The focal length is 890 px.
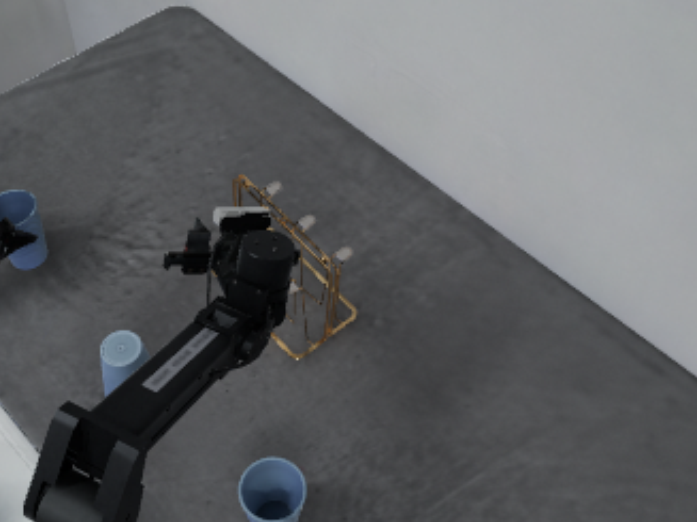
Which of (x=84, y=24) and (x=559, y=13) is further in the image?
(x=84, y=24)

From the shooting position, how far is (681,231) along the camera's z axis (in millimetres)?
1213

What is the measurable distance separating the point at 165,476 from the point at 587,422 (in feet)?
1.972

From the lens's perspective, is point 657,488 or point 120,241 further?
point 120,241

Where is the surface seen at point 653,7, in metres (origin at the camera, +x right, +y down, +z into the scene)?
(0.355, -0.297, 1.045)

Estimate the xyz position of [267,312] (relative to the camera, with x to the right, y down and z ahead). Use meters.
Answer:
(-0.089, 0.056, 0.970)

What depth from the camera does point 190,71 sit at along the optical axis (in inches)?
67.14

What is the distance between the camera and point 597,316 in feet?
4.623

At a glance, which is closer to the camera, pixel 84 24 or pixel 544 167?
pixel 544 167

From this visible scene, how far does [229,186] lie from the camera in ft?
5.036

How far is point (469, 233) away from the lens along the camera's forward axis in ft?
4.908

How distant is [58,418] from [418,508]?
0.603 meters

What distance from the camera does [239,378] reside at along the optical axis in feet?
4.317

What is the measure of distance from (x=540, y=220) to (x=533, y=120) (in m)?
0.184

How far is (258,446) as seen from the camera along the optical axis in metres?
1.254

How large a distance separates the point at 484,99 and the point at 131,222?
61.6 centimetres

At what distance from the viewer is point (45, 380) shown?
4.259 ft

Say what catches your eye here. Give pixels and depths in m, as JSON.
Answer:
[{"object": "gold cup holder", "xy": [310, 218], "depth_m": 1.316}]
